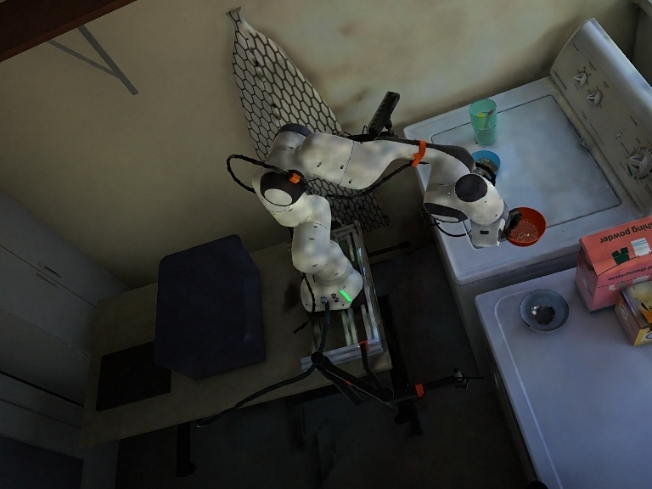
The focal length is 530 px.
From the look of it, the green cup at (485,127) is 1.72 metres from the camera.
The estimated depth of the spot at (75,280) from the camera is 2.23 metres.
The camera's distance to the dark storage tub at (212,326) comes out to 1.72 metres.
The camera sees the spot at (404,188) at a depth of 2.34 metres.
Going straight from the dark storage tub at (212,326) to the spot at (404,188) covers 1.08 metres.
The Euclidean distance from the spot at (75,280) to the silver bowl at (549,308) measures 1.85 metres.
The range from the camera to the silver bowl at (549,308) is 1.43 metres.
